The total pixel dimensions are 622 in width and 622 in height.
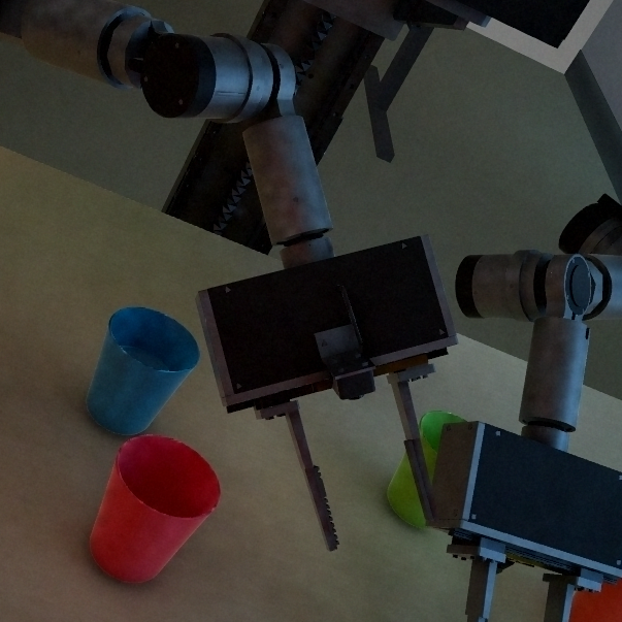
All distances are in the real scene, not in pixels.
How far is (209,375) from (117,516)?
0.929 feet

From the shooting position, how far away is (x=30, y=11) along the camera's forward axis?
84.4 cm

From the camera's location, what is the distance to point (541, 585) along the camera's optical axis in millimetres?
1032

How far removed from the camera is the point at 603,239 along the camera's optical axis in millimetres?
1160

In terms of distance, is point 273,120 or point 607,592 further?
point 607,592

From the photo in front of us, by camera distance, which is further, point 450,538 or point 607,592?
point 450,538

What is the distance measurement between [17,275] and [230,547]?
1.063ft

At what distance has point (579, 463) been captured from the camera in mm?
869

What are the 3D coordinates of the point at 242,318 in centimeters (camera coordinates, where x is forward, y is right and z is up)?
(75.1, -4.5, -0.5)

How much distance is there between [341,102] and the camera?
53.06 inches

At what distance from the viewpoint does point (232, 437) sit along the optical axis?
38.97 inches

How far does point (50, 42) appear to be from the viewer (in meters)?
0.833

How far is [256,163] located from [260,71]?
6.3 cm

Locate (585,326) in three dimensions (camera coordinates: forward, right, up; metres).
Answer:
(0.891, 0.211, -0.012)

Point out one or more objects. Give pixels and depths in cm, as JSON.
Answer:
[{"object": "red plastic cup", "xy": [141, 520], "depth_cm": 76.3}, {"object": "blue plastic cup", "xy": [132, 360], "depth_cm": 87.0}]

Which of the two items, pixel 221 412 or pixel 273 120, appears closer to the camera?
pixel 273 120

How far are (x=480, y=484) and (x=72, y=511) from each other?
29.3 cm

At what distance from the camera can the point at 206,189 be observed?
56.81 inches
